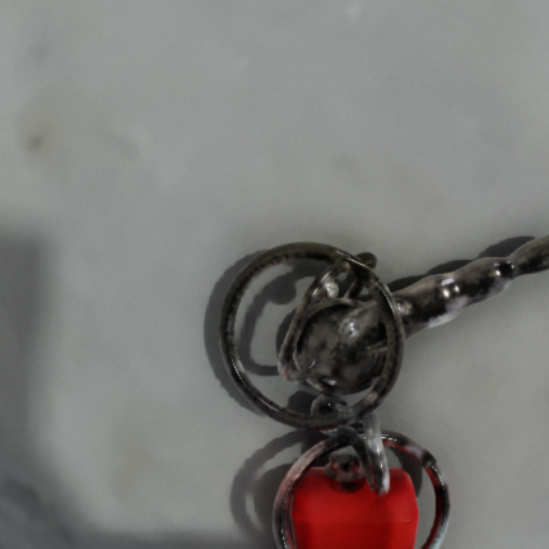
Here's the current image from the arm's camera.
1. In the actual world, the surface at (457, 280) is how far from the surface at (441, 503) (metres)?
0.037 m.
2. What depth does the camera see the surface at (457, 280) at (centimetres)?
7.6 cm.
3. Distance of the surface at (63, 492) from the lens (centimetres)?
10.1 cm.
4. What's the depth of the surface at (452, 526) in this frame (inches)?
3.6 in.
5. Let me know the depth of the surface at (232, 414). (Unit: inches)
3.7 in.
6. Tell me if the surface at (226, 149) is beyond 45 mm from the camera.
Yes.
